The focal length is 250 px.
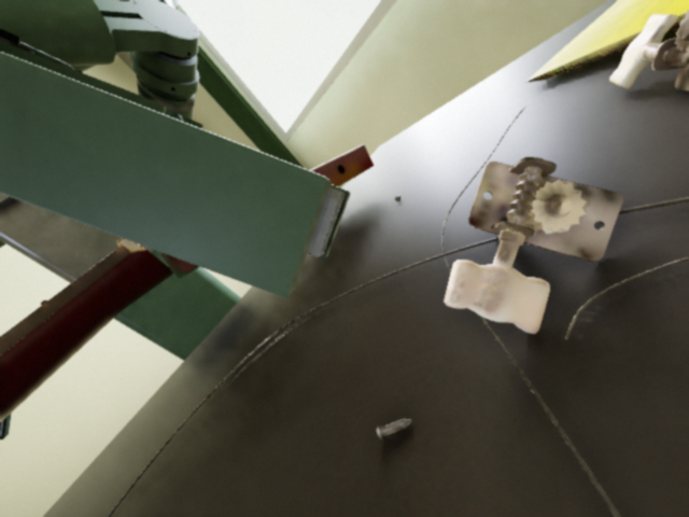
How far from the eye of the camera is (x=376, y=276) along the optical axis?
136mm

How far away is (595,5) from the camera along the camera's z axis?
630mm

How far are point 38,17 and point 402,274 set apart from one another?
1.166 ft

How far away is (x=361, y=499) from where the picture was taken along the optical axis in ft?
0.209

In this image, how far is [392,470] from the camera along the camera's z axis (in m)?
0.064

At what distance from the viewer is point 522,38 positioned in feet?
2.448

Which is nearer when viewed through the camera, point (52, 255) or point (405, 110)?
point (52, 255)

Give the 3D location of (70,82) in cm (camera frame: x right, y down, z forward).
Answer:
(-4.5, -2.9, 4.1)

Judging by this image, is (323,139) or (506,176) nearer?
(506,176)

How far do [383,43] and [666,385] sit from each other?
1.270 m

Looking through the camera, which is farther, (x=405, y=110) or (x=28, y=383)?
(x=405, y=110)

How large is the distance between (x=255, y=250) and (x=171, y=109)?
0.446 meters

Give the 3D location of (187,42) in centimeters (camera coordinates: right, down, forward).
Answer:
(-19.2, -26.4, 30.5)

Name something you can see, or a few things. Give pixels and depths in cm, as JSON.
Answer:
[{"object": "tuning peg", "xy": [494, 297], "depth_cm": 6.1}]

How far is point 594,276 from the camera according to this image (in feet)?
0.212

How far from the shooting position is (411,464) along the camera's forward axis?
62mm

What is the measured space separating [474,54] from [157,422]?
1194mm

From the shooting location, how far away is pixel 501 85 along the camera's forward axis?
228mm
